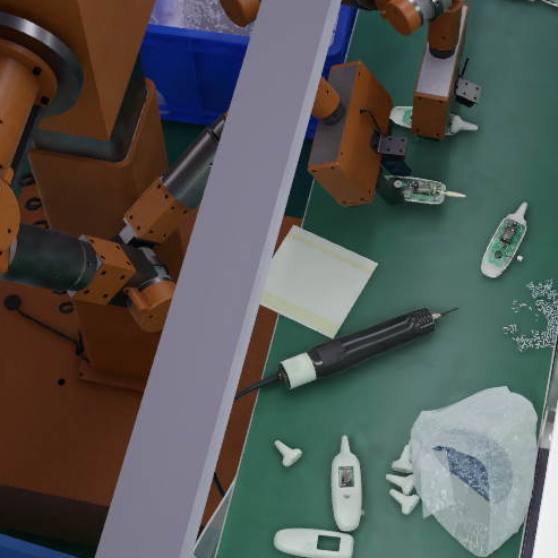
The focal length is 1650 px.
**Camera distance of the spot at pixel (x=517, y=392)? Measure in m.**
about 2.04 m

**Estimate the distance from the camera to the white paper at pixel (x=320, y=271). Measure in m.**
about 2.13 m

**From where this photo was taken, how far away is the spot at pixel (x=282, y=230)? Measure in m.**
about 2.75 m

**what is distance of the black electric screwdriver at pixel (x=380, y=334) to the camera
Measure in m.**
about 2.05 m

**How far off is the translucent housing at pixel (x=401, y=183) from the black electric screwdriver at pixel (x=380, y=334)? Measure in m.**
about 0.22 m

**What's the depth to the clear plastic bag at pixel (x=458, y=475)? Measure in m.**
about 1.98 m

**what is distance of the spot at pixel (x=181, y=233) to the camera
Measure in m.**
about 2.75 m

